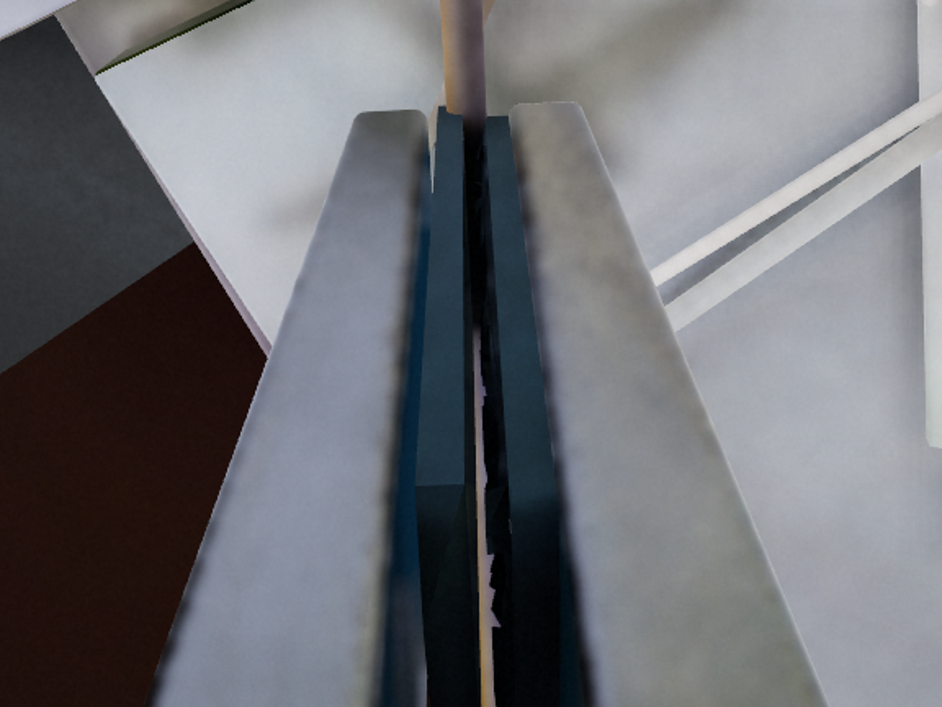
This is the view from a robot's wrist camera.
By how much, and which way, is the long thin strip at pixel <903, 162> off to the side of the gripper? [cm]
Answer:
Right 4.4 cm
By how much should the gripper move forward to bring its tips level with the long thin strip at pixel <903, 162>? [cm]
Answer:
1.8 cm
